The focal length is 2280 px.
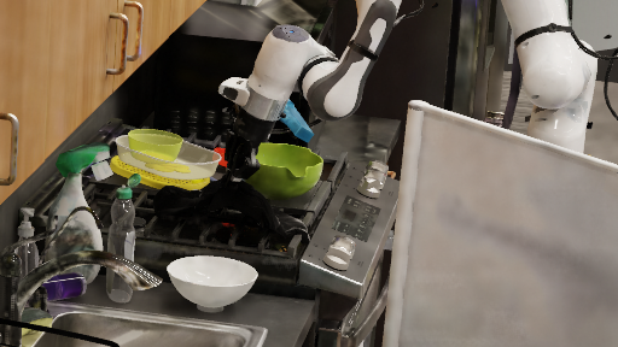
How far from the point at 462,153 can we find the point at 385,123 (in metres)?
1.95

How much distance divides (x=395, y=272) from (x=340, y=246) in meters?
0.56

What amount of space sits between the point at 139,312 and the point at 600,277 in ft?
3.34

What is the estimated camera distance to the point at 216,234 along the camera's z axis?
4.62 m

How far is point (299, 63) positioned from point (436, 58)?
150.8 centimetres

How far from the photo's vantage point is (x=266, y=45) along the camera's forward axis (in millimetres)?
4347

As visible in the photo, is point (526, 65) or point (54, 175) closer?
point (526, 65)

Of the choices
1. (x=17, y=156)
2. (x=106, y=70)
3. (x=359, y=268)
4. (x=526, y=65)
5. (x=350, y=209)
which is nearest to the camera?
(x=17, y=156)

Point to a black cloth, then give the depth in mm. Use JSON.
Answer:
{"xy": [164, 199], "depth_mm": 4485}

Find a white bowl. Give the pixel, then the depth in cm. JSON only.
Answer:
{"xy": [221, 289], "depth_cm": 431.1}

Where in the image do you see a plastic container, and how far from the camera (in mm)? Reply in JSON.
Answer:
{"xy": [186, 165], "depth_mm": 4756}

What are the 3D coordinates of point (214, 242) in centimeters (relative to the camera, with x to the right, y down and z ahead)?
(-18.8, 13.8, 452.5)

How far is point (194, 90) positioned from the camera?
17.327 feet

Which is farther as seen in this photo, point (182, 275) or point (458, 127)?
point (182, 275)

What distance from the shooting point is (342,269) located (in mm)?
4495

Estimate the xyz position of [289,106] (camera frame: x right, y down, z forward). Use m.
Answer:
(-0.039, -0.132, 4.482)

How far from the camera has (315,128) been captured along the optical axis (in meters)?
5.47

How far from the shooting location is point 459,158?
12.780ft

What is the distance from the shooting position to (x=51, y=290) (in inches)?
170.83

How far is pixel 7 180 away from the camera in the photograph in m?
3.21

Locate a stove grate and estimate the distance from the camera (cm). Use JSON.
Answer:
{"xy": [178, 229], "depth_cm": 453.0}
